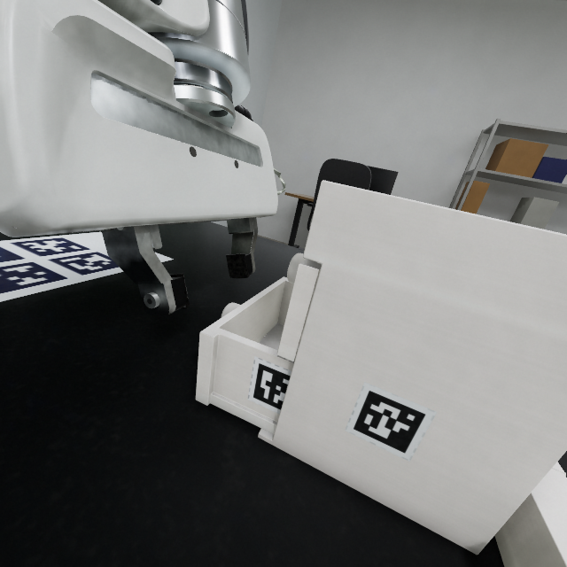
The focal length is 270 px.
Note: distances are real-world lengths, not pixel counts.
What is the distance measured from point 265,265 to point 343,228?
29.8cm

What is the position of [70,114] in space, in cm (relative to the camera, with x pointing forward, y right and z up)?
(8.7, -6.9, 5.5)

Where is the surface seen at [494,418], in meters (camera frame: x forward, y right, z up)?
(0.088, 0.070, -0.045)

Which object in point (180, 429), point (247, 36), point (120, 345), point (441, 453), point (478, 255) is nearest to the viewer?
point (478, 255)

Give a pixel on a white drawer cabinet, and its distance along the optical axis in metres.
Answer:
(462, 343), 0.086 metres

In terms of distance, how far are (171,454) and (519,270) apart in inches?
5.65

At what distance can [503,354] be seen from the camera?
82 mm

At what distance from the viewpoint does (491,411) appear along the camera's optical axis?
0.288 ft

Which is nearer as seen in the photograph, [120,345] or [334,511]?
[334,511]

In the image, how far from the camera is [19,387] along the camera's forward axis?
12.8 centimetres

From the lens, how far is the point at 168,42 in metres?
0.117

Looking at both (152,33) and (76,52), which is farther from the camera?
(152,33)

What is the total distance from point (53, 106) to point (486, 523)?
20.3 centimetres

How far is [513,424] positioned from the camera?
3.40 inches

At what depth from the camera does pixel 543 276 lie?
0.241 ft

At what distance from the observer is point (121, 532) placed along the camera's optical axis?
0.088 m

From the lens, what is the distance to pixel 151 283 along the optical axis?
13.7cm

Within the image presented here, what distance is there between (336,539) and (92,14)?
0.199 metres
